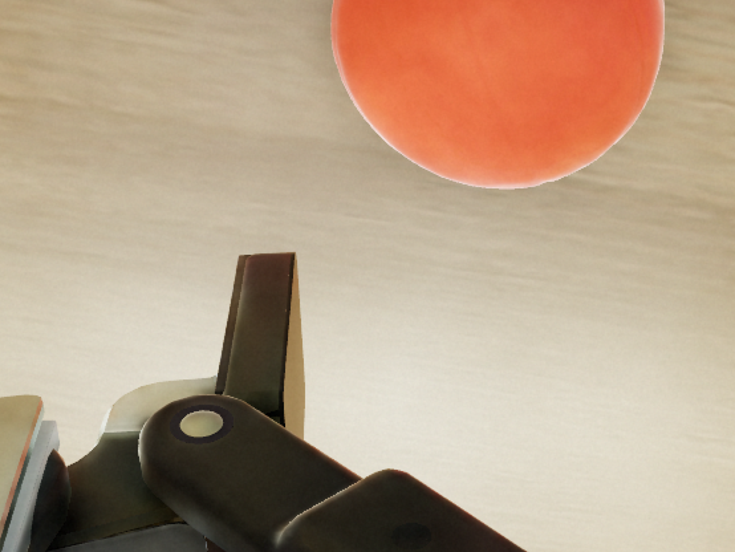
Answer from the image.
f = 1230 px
Which one is farther, camera-wise: the red tomato at (455, 56) or pixel (340, 344)?
Pixel (340, 344).
Does pixel (400, 137) lie farther from the camera than pixel (242, 126)? (Y/N)
N.
Can you estimate how far the red tomato at (455, 56) is from pixel (673, 304)?
0.114 m.
How far away from the viewer does pixel (482, 185) sit?
0.201 m.
What's the range from the camera to pixel (646, 396)?
0.288 m.
